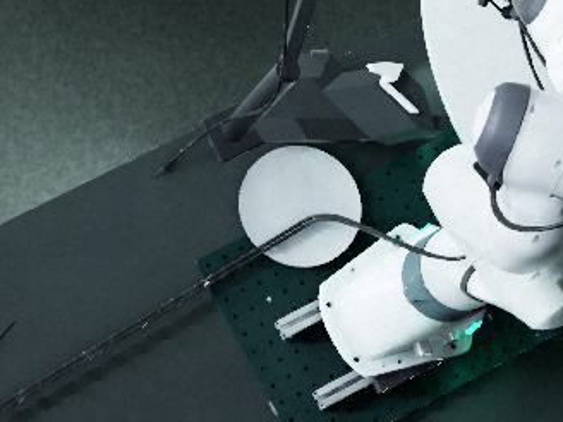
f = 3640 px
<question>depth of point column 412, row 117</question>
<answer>4.75 m.</answer>
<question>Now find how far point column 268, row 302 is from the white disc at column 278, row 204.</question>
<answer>I'd say 0.13 m.</answer>
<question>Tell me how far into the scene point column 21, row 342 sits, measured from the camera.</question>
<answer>It's 4.68 m away.</answer>
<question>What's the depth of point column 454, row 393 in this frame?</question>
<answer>Depth: 4.80 m.</answer>
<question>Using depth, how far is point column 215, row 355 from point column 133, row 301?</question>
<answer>Around 0.13 m.</answer>
